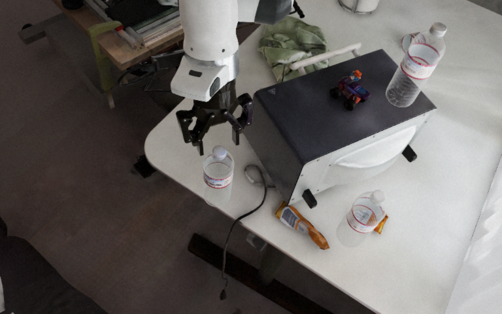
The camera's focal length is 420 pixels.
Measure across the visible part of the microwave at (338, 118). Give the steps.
Actual size ~ 30.3 cm
Endpoints: (310, 57), (366, 178)
Size in the image = sqrt((366 - 310)**2 + (178 - 57)**2) = 133 px
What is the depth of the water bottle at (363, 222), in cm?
82.7
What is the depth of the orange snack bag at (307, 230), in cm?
92.4
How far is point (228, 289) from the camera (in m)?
1.598
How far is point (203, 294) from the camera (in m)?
1.580
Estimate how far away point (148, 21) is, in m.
1.259
